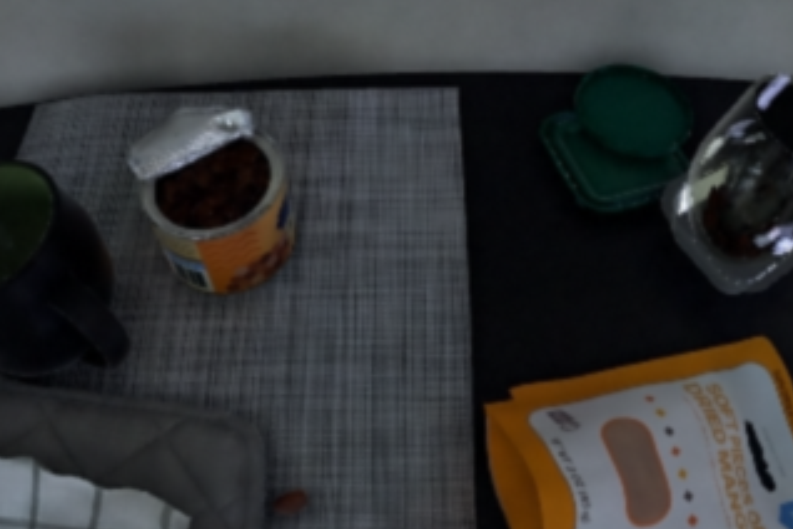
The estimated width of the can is 0.08 meters.
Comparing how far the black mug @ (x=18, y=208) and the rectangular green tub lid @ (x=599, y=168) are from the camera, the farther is the rectangular green tub lid.
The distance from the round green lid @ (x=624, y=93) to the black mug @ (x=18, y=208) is 0.41 meters.
